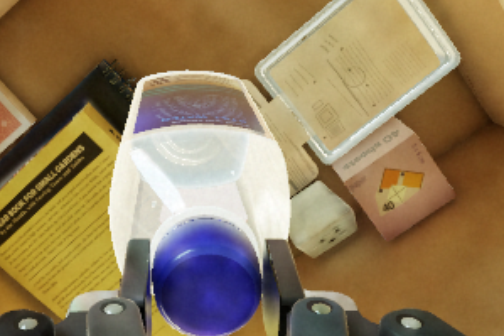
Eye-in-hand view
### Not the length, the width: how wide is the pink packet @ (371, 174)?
About 59 mm

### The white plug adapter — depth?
About 466 mm

